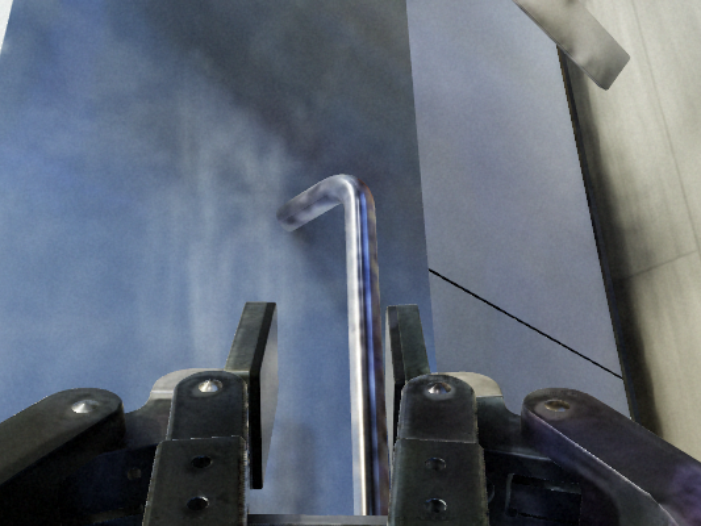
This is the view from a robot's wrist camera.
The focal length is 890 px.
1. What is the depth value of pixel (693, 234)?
94.7 cm
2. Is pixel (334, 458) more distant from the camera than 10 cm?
yes
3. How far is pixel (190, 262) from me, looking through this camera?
21.9 cm
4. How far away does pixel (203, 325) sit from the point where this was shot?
21.4 cm
